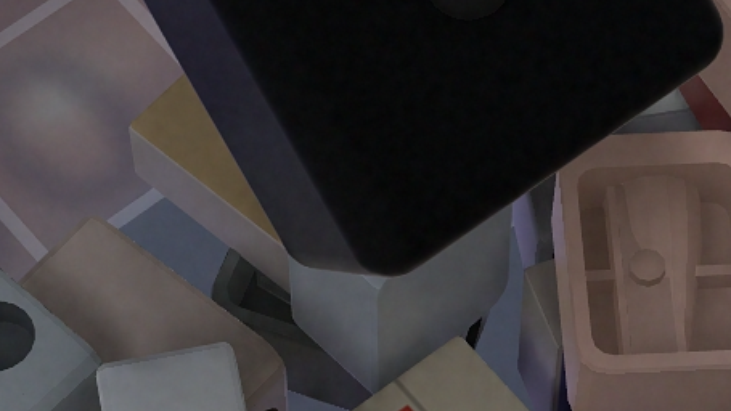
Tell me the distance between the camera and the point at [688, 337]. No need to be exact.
34 centimetres
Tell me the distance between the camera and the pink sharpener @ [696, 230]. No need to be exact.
35 centimetres
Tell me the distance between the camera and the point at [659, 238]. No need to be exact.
35 centimetres
